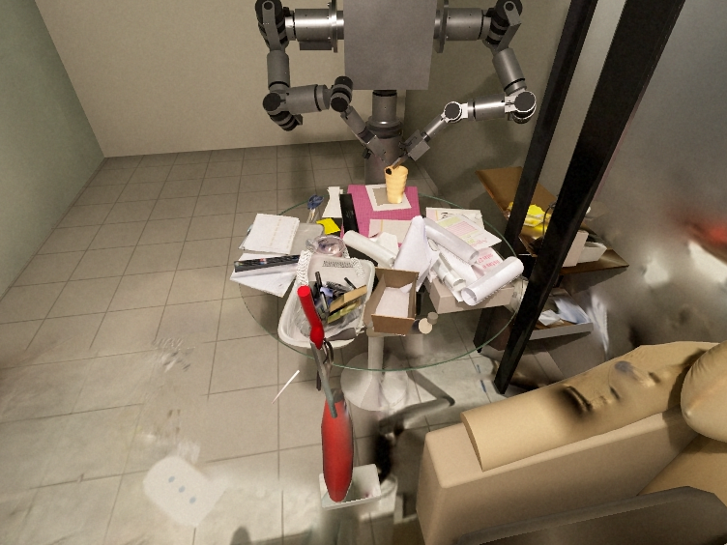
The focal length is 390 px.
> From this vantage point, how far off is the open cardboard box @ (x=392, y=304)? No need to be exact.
117 cm
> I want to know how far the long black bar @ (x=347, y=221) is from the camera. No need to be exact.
151 cm
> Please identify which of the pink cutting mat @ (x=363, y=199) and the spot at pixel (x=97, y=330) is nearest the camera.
the pink cutting mat @ (x=363, y=199)
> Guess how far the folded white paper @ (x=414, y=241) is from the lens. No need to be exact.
118 cm
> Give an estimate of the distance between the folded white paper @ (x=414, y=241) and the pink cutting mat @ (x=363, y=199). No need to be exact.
53 cm
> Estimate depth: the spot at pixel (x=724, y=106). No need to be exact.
104 cm
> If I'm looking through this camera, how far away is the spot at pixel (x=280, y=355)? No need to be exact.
194 cm
